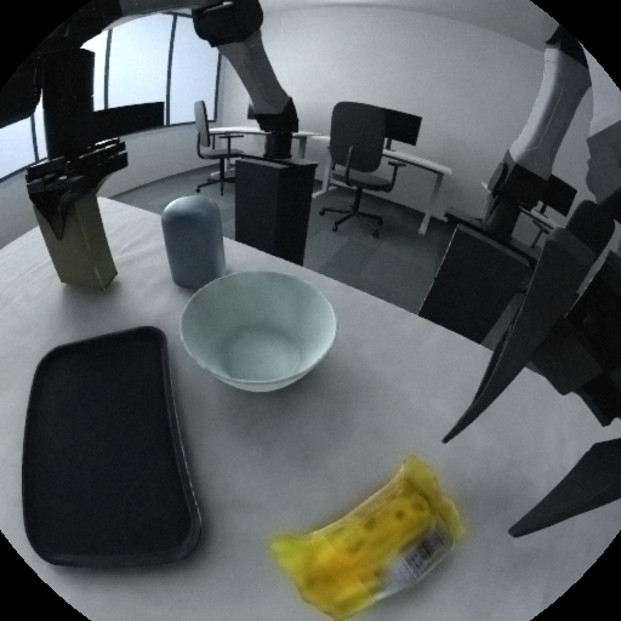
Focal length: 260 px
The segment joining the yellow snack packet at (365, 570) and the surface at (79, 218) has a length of 14.6 inches.
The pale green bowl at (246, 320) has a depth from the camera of 9.4 inches.
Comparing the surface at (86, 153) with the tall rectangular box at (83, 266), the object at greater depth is the tall rectangular box at (83, 266).
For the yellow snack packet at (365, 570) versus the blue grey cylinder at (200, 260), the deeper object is the blue grey cylinder.
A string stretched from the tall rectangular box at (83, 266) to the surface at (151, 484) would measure 10.2 inches.
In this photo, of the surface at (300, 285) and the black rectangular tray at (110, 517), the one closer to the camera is the black rectangular tray at (110, 517).
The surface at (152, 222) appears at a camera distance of 16.4 inches.
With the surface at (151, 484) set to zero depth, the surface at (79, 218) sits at 2.3 inches.
